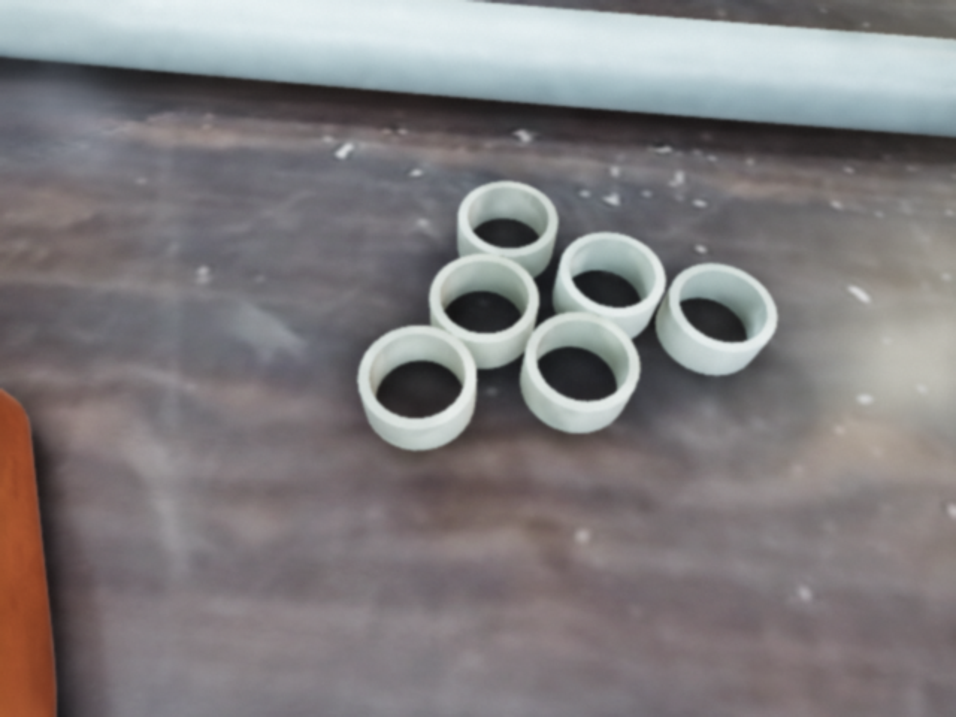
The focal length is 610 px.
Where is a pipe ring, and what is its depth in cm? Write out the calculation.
Position in the image: (529, 197)
Edge pixels: (458, 211), (555, 238)
Size in the image = sqrt((555 - 458)^2 + (238 - 211)^2) = 101 px
Real size: about 2.1 cm
Distance = focal length * real size / size in the image = 610 * 2.1 / 101 = 12.7 cm
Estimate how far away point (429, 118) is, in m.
0.158
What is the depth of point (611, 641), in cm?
9.8
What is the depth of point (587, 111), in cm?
16.2
